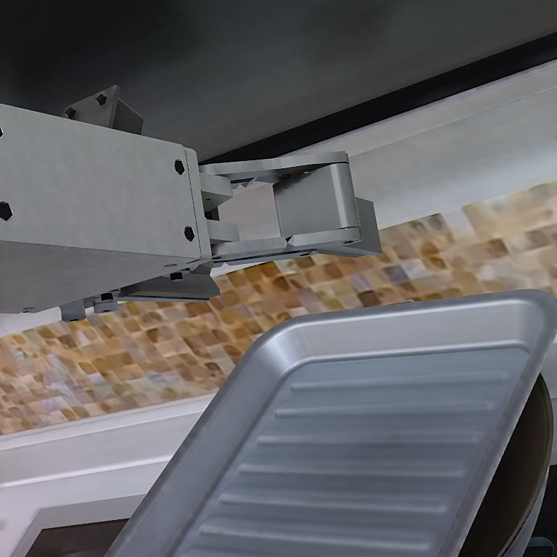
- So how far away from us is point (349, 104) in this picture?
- 785 mm.
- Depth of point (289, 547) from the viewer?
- 727 mm.
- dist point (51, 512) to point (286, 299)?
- 454 mm.
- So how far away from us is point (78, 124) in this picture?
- 322 mm.
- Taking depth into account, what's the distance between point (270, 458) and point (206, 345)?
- 329 mm.
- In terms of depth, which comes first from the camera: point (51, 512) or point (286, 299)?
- Point (286, 299).
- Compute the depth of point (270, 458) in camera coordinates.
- 822 mm.
